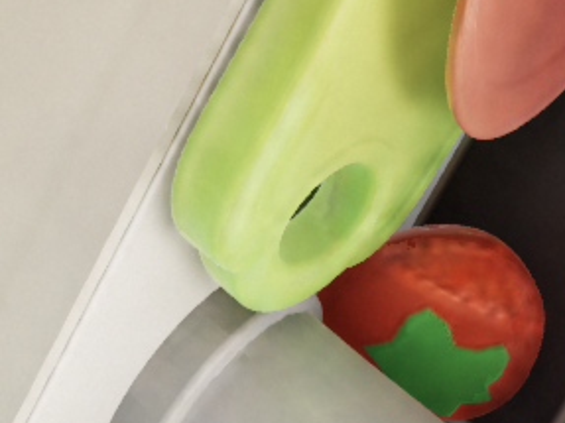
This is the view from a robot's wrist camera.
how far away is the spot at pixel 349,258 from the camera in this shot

Approximately 20.3 cm

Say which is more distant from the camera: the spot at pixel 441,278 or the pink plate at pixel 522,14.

The spot at pixel 441,278

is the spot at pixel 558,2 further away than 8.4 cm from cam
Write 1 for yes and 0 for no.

1

